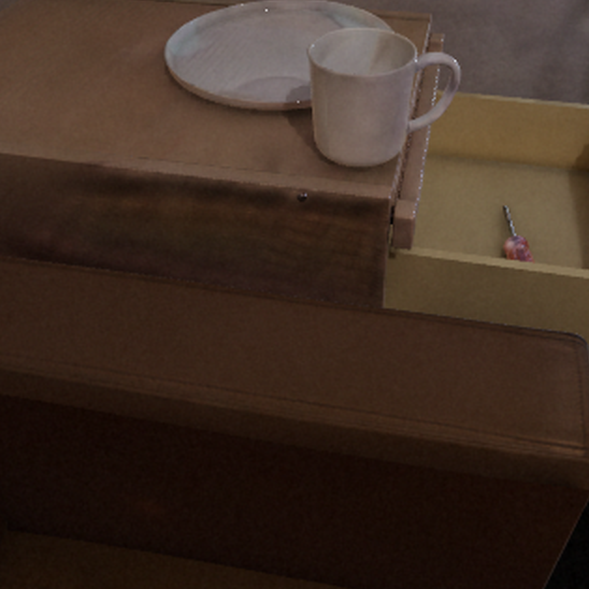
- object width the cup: 13 cm
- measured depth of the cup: 56 cm
